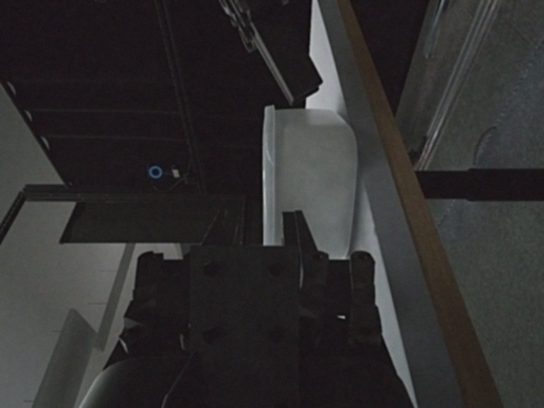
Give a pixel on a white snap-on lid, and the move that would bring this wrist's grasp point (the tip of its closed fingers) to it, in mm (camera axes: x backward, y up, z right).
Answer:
(270, 163), offset (-9, 40, 6)

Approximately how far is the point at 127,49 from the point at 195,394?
1402mm

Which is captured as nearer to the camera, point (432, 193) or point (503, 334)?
point (432, 193)

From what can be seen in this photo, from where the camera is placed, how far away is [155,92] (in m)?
1.403

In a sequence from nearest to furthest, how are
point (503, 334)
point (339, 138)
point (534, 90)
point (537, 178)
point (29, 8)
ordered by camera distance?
point (339, 138), point (537, 178), point (534, 90), point (503, 334), point (29, 8)

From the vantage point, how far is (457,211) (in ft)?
4.369

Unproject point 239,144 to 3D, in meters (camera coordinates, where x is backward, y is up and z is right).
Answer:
(-1.568, 0.259, -0.140)

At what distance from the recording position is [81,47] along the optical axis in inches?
49.63

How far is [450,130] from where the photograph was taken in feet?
4.541

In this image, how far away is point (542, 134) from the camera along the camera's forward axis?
913 mm

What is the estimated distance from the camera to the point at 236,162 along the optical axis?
1.659 m

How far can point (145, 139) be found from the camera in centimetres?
158.5

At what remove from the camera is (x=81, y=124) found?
149.9 centimetres

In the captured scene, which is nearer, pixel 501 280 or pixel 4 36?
pixel 501 280

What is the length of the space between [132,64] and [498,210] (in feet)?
4.262

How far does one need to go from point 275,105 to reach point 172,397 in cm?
144.2

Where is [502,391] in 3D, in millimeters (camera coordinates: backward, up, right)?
(-1071, -554, 682)

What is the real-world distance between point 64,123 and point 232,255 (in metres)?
1.679
